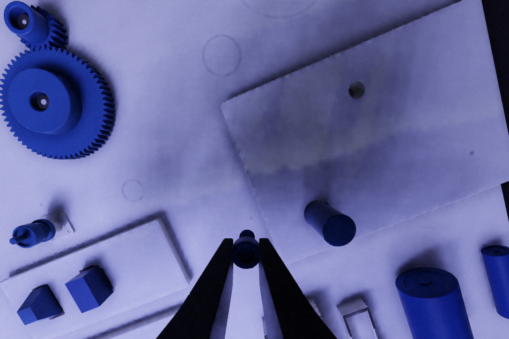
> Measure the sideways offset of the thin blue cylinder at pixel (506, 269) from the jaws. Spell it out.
right: one hundred sixty-seven millimetres
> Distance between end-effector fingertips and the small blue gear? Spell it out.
one hundred fifty-six millimetres
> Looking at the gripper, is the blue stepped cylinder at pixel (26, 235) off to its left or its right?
left
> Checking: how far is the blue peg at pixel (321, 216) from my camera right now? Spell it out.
one hundred twenty-seven millimetres
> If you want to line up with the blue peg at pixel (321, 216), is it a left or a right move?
right
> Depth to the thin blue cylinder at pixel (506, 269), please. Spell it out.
one hundred sixty millimetres
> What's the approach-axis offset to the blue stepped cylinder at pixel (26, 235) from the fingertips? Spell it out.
twenty-one millimetres
